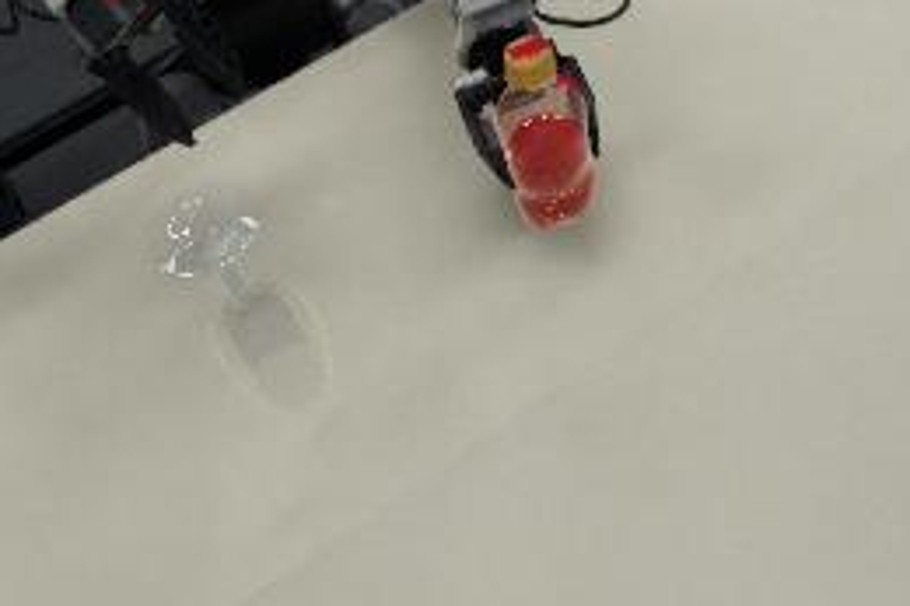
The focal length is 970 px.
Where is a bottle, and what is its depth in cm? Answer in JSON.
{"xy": [533, 159], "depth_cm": 62.7}
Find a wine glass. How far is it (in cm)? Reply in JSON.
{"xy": [281, 348], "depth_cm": 60.8}
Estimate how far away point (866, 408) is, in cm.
59.8
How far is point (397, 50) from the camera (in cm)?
86.5
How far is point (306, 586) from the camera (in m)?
0.594
